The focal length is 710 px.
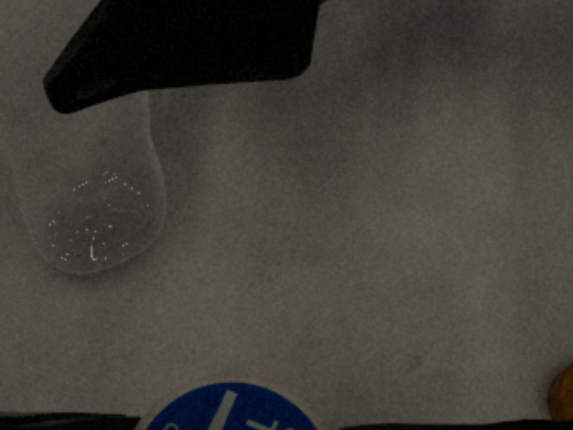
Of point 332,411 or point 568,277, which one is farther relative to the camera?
point 568,277

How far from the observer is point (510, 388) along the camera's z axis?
0.31m

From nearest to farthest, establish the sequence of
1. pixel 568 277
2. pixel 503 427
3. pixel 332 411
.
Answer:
pixel 503 427
pixel 332 411
pixel 568 277

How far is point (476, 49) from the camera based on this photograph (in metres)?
0.42

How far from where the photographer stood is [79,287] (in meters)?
0.31

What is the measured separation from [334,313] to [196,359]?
0.07 m

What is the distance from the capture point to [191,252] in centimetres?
32.9

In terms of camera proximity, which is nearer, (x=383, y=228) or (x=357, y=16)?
(x=383, y=228)

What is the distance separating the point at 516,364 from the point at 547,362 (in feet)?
0.05

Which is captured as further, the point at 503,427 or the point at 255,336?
the point at 255,336

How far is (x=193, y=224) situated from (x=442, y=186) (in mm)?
127

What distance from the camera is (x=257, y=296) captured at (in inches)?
12.59

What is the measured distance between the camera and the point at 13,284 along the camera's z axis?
31.1cm

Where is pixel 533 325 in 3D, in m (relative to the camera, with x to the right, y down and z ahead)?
(0.110, 0.050, 0.324)

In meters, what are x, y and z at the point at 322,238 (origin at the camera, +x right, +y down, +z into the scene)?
(0.017, 0.011, 0.340)

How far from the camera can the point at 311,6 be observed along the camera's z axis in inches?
8.09

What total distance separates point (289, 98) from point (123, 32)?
19.5 cm

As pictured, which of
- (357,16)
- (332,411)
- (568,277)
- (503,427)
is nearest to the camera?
(503,427)

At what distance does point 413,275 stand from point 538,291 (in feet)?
0.19

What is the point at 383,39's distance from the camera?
1.368 feet

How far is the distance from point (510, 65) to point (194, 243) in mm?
211

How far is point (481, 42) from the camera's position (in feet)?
1.38

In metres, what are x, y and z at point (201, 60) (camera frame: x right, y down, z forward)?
(-0.027, -0.048, 0.223)
